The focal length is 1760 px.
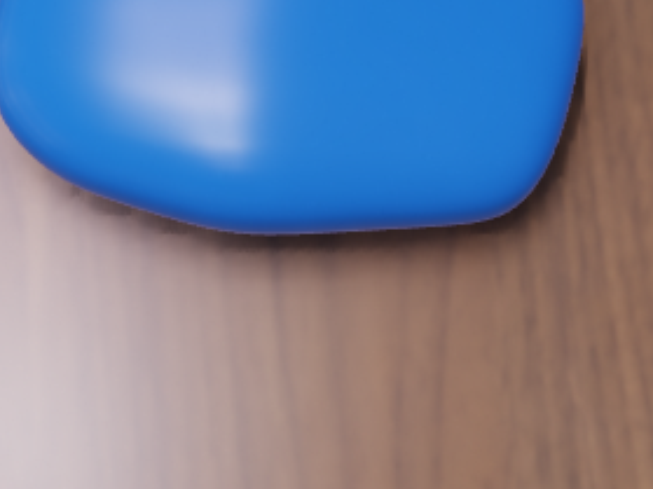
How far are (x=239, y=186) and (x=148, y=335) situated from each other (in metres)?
0.040

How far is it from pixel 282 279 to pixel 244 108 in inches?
1.64

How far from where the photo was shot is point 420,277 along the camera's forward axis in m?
0.359

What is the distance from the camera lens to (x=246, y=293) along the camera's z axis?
35.6 centimetres

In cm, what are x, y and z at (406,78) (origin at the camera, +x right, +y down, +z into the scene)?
(1.5, -3.2, 33.7)

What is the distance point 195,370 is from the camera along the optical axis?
0.352 metres

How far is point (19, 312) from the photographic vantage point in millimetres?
352

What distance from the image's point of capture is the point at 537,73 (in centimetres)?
34.3

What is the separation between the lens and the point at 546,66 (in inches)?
13.53

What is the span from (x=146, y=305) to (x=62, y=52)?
0.054 m

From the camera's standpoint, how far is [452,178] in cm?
33.8

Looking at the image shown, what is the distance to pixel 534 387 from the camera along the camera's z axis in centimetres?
35.4

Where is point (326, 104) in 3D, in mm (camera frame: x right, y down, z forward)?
(0, -26, 334)

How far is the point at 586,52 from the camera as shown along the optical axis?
14.65 inches

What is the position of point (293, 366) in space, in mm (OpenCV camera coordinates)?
(-7, 24, 353)
